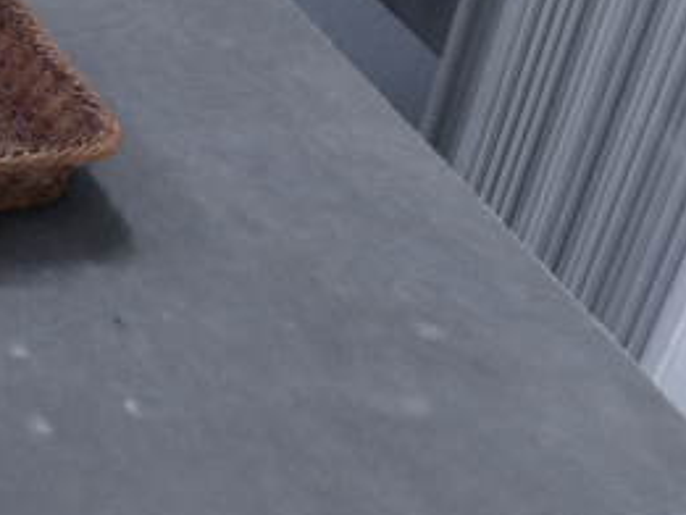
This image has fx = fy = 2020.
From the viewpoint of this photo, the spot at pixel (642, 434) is 1.3 m away.
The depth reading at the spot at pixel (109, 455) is 1.2 m.
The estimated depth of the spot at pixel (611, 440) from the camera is 1.3 m.
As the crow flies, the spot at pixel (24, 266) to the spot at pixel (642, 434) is 0.4 m.
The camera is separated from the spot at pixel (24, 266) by 1.3 m.
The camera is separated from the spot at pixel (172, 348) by 1.3 m.
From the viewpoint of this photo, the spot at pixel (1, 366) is 1.2 m away.
